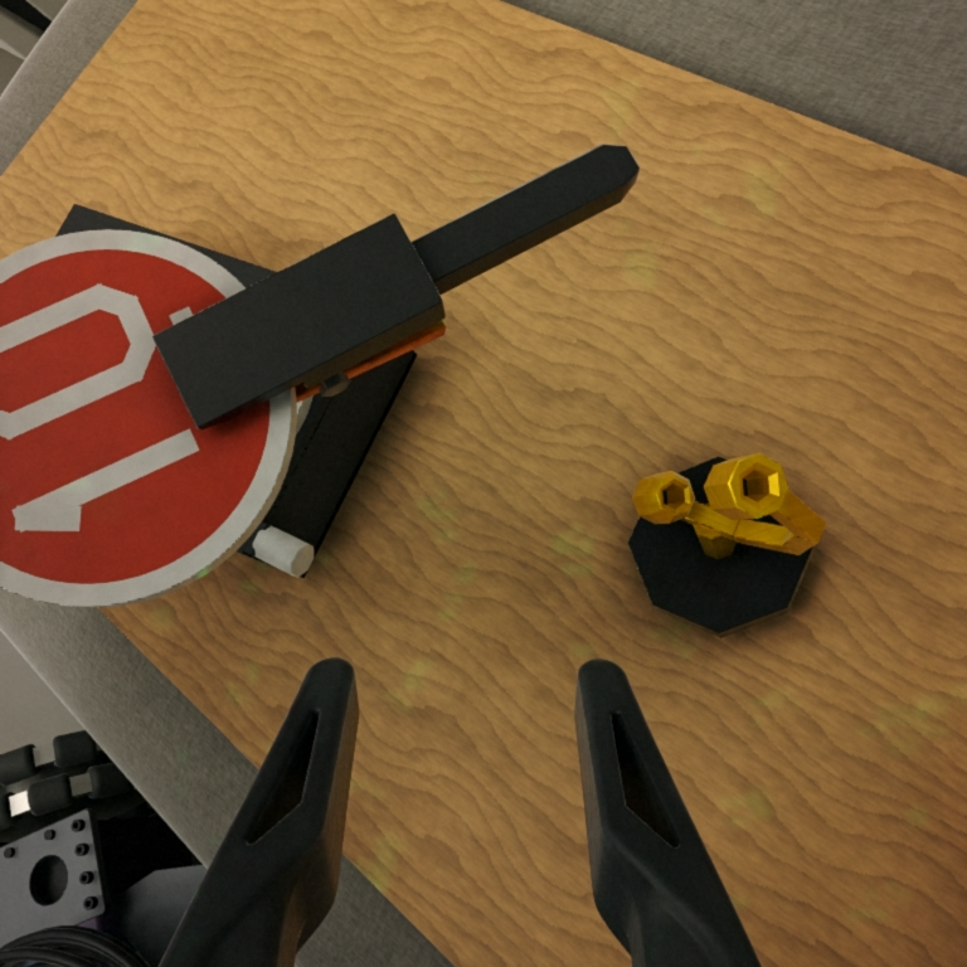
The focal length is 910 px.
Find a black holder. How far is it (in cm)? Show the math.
Location: (383, 309)
Endpoints: (181, 396), (638, 164)
Size in pixels = √((638 - 181)² + (396 - 164)²) = 513 px
True size ≈ 8.3 cm
Distance = focal length · true size / size in pixels = 910 · 8.3 / 513 = 14.7 cm
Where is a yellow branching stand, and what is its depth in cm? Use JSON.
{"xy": [756, 544], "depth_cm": 21.8}
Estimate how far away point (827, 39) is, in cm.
31.6
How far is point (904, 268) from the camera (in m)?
0.264
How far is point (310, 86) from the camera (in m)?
0.361
